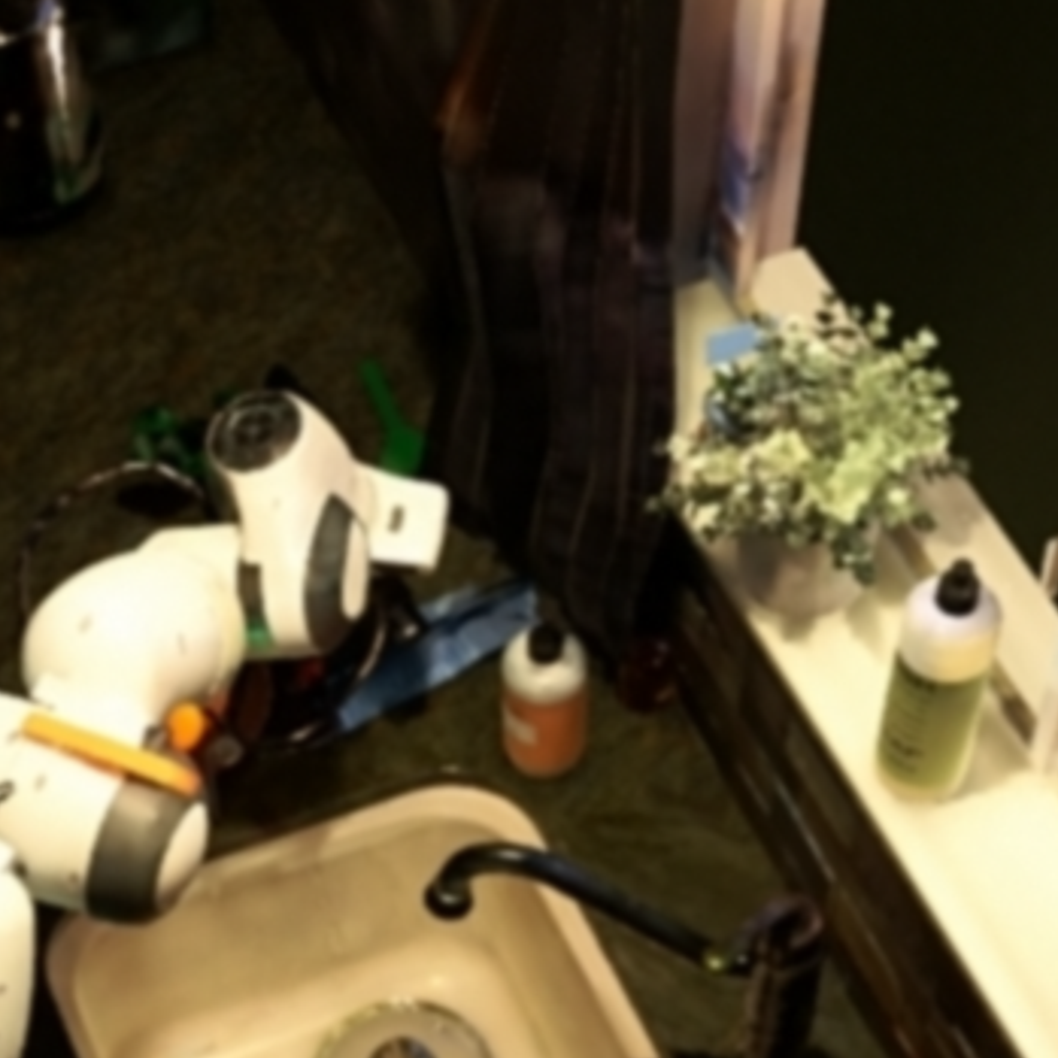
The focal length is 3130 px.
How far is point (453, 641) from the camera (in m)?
2.536
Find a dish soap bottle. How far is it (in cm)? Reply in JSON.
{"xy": [914, 747], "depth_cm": 204.9}
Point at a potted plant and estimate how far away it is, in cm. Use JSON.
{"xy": [835, 438], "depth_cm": 211.4}
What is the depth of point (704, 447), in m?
2.102
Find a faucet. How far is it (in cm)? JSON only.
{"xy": [765, 1004], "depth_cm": 216.5}
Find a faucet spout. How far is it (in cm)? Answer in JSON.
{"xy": [538, 865], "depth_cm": 211.0}
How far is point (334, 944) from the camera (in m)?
2.581
